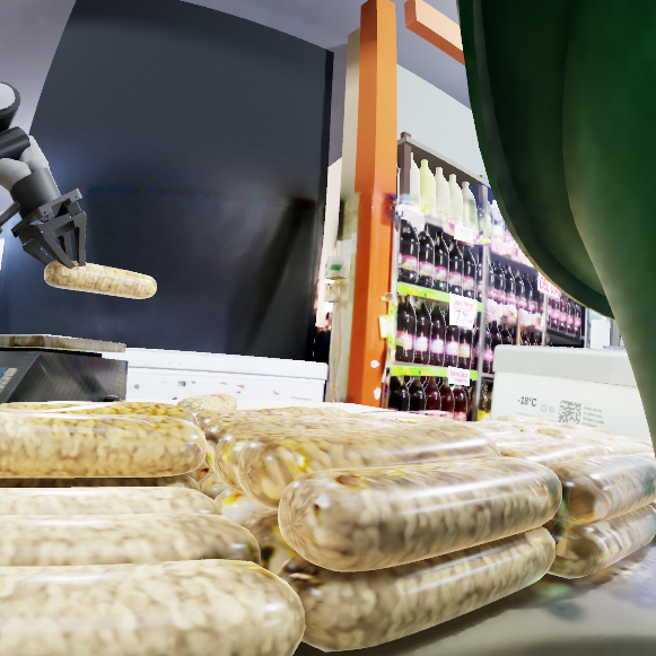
- Range to the filled nut bag at (130, 289)?
A. 11.8 cm B. 5.4 cm C. 56.4 cm D. 25.8 cm
- C. 56.4 cm
- Range to the surface at (90, 519)?
A. 5.8 cm B. 9.4 cm C. 3.7 cm D. 15.0 cm
- D. 15.0 cm
- Range to the surface at (402, 481)?
A. 24.6 cm B. 15.3 cm C. 39.6 cm
- B. 15.3 cm
- Range to the surface at (550, 554)?
A. 13.0 cm B. 18.8 cm C. 9.0 cm D. 6.2 cm
- B. 18.8 cm
- Range to the surface at (637, 292)?
A. 5.5 cm B. 8.4 cm
- B. 8.4 cm
